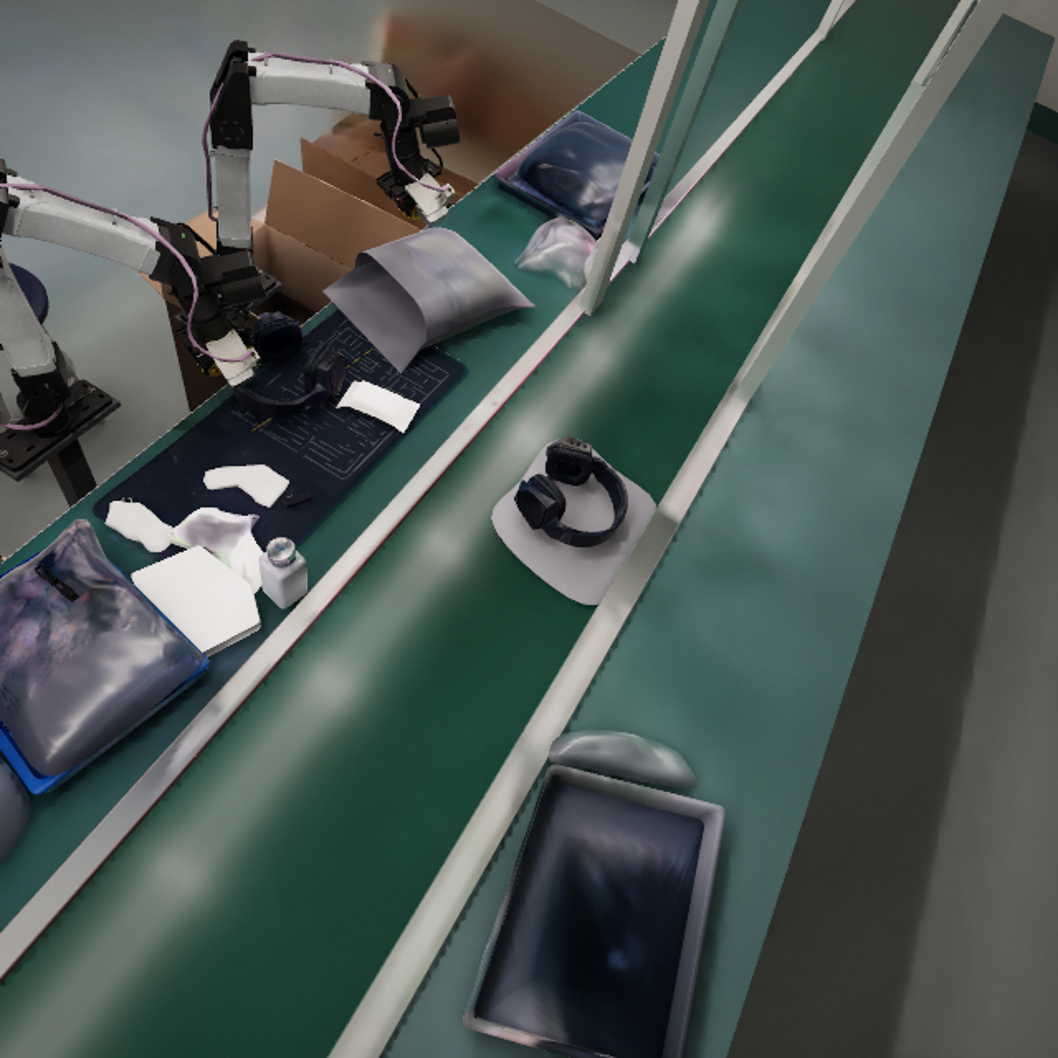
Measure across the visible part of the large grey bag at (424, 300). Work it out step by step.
Actual span: about 29.4 cm
Opposite edges: (376, 347), (477, 251)
Span in pixels = sqrt((477 - 376)^2 + (347 - 251)^2) = 139 px
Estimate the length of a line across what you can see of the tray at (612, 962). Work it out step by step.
Actual span: about 27.7 cm
Opposite edges: (504, 896), (703, 946)
Span in pixels = sqrt((703 - 504)^2 + (946 - 896)^2) = 205 px
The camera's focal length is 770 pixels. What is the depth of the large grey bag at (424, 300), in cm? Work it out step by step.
Distance = focal length * actual span / span in pixels = 770 * 29.4 / 139 = 162.9 cm
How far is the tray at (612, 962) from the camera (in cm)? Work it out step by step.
Distance = focal length * actual span / span in pixels = 770 * 27.7 / 205 = 104.0 cm
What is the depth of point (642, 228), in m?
1.812
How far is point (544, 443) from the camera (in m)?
1.512
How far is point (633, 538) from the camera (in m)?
1.427
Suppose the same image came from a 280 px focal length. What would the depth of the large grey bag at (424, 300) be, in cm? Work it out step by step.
Distance = focal length * actual span / span in pixels = 280 * 29.4 / 139 = 59.2 cm
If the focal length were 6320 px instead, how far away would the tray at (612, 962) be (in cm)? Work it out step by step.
Distance = focal length * actual span / span in pixels = 6320 * 27.7 / 205 = 854.0 cm
